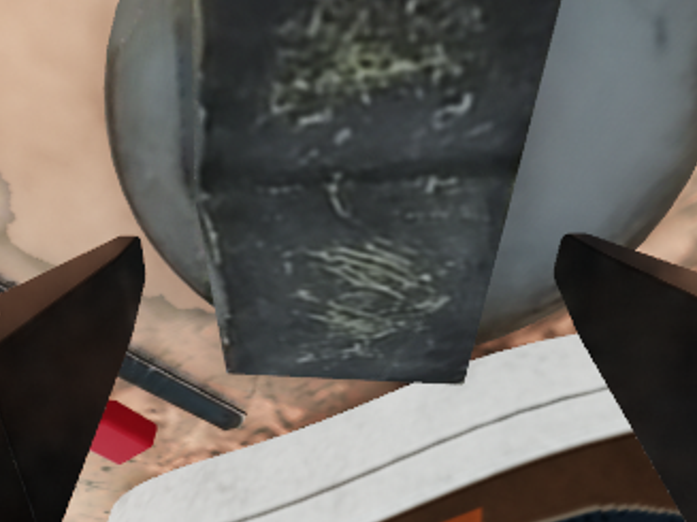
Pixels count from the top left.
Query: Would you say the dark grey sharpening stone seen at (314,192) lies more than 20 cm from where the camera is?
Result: No.
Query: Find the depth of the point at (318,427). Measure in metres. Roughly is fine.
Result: I'd estimate 0.19 m.
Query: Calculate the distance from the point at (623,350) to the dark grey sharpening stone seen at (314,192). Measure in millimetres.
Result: About 64 mm apart.
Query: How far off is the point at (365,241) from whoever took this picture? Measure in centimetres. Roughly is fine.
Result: Somewhere near 13 cm.
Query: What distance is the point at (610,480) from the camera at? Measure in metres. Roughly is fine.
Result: 0.14 m.
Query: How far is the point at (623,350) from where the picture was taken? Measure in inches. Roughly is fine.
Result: Its depth is about 4 in.
